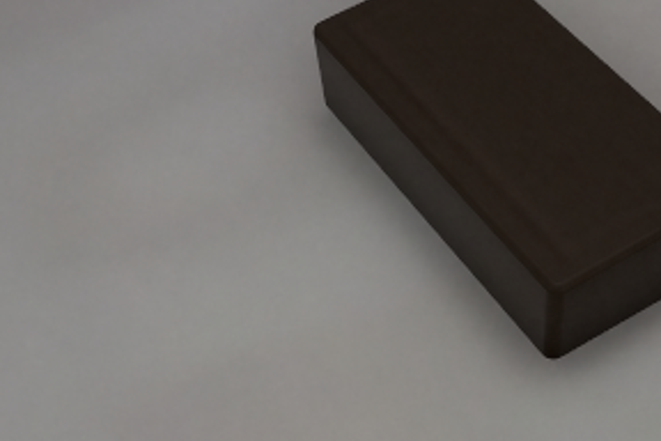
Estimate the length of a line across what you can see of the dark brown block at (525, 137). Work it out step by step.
Real size: about 3.0 cm
Opposite edges: (429, 222), (608, 66)
Apparent size = sqrt((608 - 429)^2 + (222 - 66)^2) = 237 px
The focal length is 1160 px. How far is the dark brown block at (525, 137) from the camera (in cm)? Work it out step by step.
Depth = focal length * real size / apparent size = 1160 * 3.0 / 237 = 14.7 cm
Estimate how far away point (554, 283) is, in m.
0.13
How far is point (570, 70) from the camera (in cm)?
15.0
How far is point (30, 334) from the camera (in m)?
0.15
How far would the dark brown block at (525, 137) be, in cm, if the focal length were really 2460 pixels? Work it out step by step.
Depth = focal length * real size / apparent size = 2460 * 3.0 / 237 = 31.1 cm
